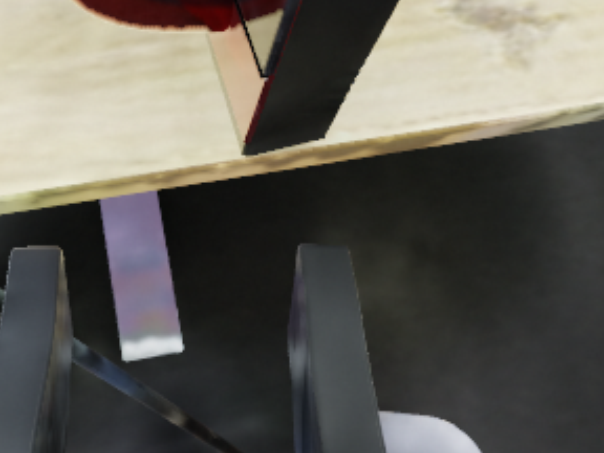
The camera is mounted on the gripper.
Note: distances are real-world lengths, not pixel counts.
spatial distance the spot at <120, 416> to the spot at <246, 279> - 9.0 inches
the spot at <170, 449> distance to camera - 40.5 inches
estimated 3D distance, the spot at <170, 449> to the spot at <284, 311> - 8.6 inches
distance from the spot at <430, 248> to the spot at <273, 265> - 8.2 inches
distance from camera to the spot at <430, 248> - 44.9 inches
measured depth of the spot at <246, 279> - 42.9 inches
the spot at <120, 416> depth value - 40.4 inches
